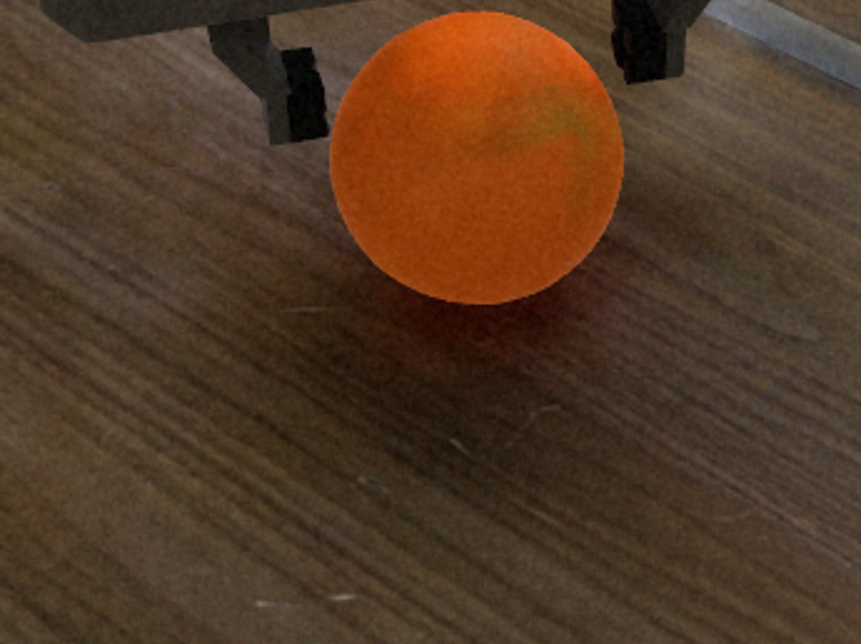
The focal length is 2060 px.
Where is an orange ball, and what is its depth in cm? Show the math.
Pixel: (480, 170)
Endpoints: (329, 158), (623, 158)
Span in pixels = 623 - 329 = 294 px
Real span ≈ 7.5 cm
Depth = focal length * real span / span in pixels = 2060 * 7.5 / 294 = 52.6 cm
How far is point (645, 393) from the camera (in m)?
0.537
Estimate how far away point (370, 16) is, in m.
0.657
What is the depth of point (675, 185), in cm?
59.8
